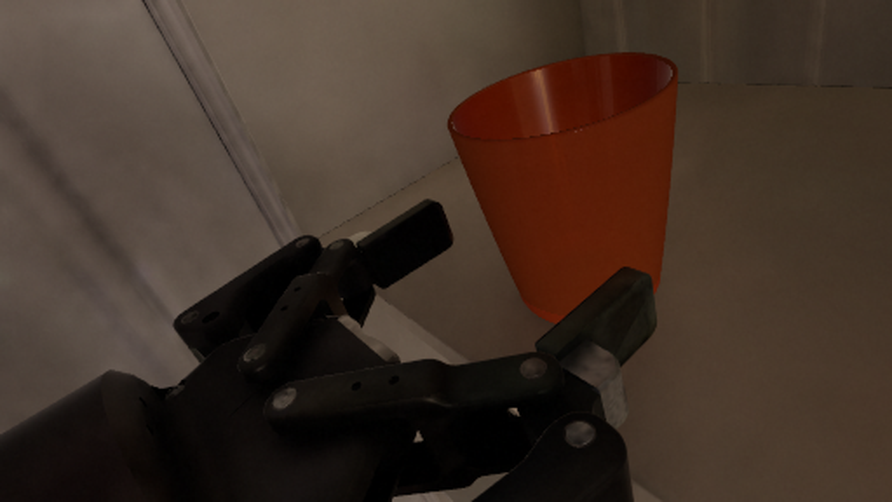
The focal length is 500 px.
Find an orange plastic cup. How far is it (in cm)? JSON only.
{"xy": [567, 196], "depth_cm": 15.0}
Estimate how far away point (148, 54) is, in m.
0.401
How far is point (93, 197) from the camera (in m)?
0.397
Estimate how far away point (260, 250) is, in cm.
49.6
